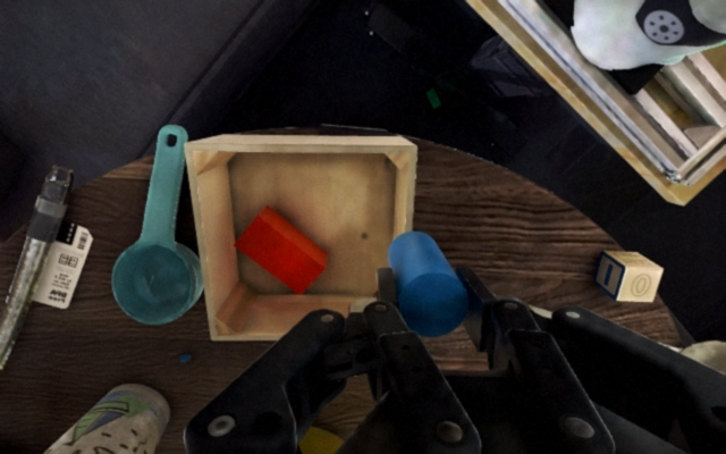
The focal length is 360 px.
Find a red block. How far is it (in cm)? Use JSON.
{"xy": [278, 246], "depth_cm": 24.9}
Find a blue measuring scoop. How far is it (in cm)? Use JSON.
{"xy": [159, 265], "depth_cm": 28.6}
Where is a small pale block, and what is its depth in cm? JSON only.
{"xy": [613, 268], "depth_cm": 28.4}
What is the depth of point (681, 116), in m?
0.508
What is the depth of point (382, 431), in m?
0.077
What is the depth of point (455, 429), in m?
0.069
